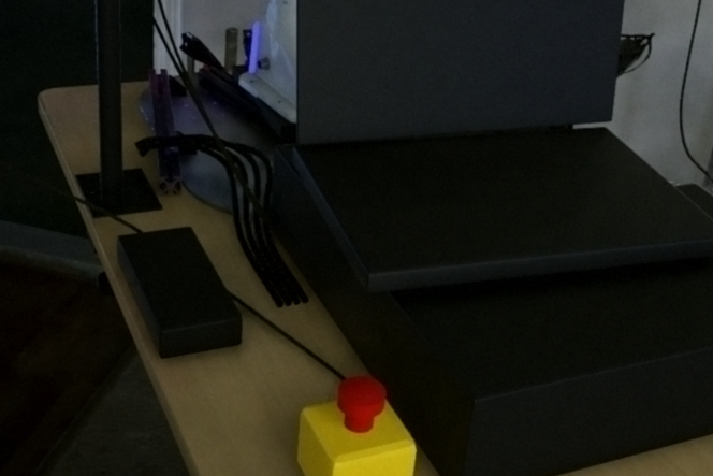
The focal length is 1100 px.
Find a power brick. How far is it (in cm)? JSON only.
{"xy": [171, 268], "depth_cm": 108.8}
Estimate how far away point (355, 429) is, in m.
0.857
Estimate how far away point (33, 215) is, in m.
3.071
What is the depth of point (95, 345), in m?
2.531
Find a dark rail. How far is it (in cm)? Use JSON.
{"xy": [163, 103], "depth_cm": 145.9}
